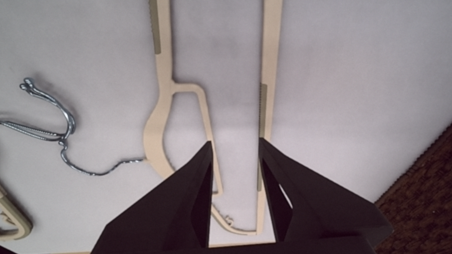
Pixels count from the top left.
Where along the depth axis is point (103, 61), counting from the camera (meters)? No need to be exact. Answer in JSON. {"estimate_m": 0.12}
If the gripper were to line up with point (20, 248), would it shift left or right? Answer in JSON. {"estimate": "left"}
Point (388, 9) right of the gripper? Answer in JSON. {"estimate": true}
